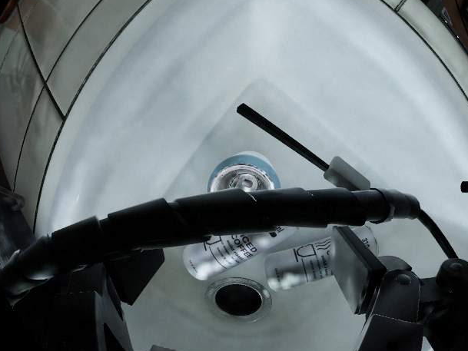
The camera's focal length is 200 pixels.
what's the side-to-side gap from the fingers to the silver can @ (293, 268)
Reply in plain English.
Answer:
The lateral shift required before the jaws line up with the silver can @ (293, 268) is 46 mm to the right.
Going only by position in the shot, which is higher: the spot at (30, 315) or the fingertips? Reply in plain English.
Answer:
The fingertips are higher in the shot.
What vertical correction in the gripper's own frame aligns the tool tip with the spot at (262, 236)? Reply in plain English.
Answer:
The TCP, moving up or down in the gripper's own frame to center on the spot at (262, 236), needs to go 64 mm down.
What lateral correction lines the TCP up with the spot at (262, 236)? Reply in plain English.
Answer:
Relative to the jaws, the side-to-side position of the spot at (262, 236) is 7 mm to the right.
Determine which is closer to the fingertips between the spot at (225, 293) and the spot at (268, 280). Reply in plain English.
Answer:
Of the spot at (225, 293) and the spot at (268, 280), the one with less distance to the fingertips is the spot at (268, 280).
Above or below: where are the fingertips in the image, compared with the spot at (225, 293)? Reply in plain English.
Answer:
In the image, the fingertips are above the spot at (225, 293).
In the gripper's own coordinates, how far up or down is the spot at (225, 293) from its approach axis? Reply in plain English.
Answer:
The up/down offset of the spot at (225, 293) from the tool axis, in the end effector's frame, is 248 mm down.
